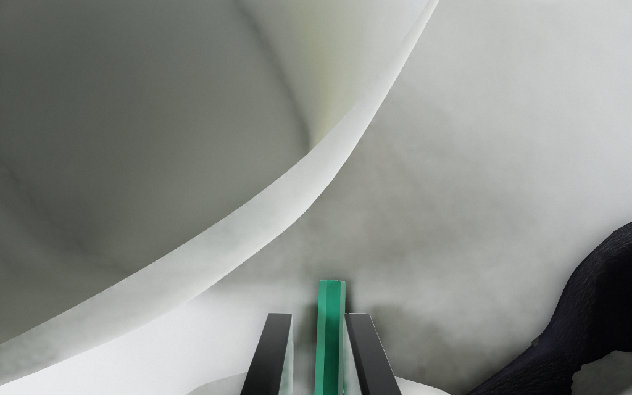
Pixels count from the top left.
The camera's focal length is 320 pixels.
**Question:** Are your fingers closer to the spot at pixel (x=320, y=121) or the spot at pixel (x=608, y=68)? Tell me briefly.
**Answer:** The closer one is the spot at pixel (x=320, y=121).

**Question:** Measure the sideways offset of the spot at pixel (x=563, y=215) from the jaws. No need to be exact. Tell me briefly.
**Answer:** 4 in to the right, roughly.

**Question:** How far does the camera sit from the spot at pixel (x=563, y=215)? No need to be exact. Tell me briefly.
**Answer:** Estimated at 5 in.

